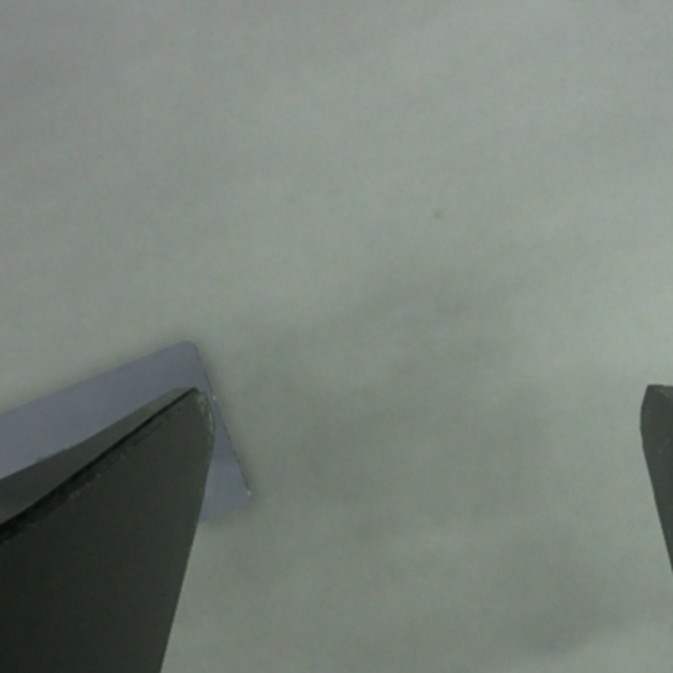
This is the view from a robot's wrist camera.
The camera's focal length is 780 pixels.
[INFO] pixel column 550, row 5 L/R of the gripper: right
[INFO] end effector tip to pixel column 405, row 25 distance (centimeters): 14.5
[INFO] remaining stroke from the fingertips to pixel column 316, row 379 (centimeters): 5.2
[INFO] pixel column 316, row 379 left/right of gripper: left
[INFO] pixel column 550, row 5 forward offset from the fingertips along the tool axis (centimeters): 14.8
